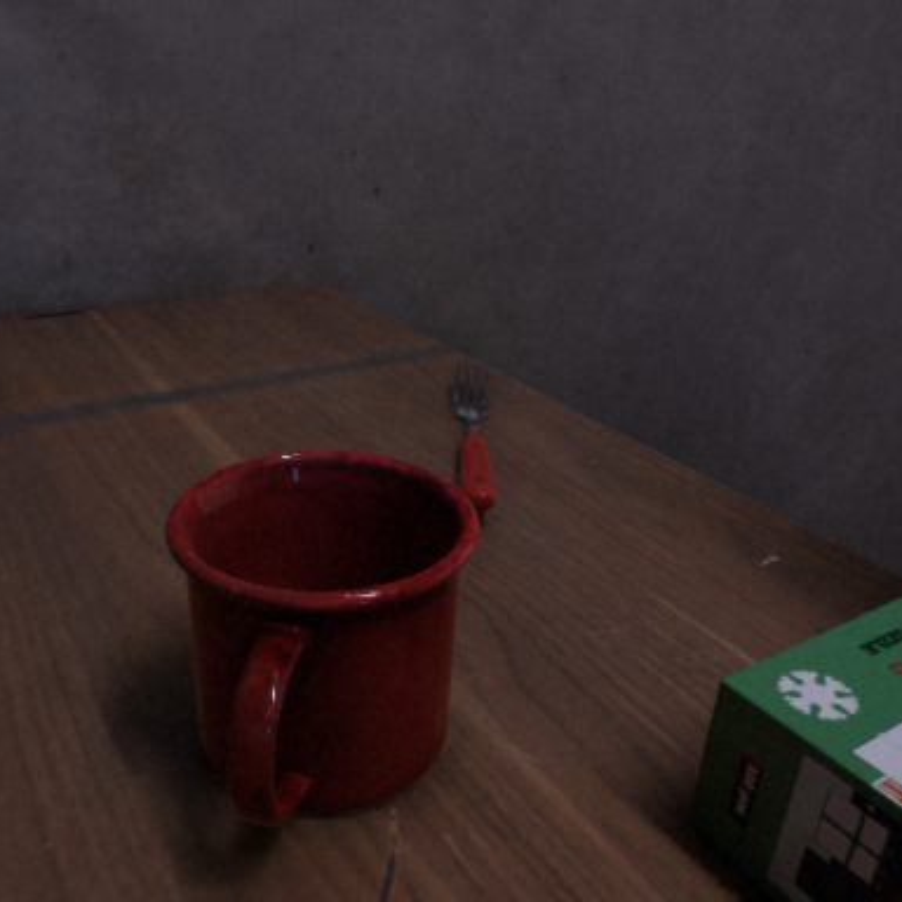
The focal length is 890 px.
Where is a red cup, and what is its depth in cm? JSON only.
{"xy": [318, 625], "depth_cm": 23.3}
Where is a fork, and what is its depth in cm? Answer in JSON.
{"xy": [473, 463], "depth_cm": 45.1}
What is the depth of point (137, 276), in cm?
75.6
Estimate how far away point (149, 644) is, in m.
0.336
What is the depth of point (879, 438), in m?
1.386
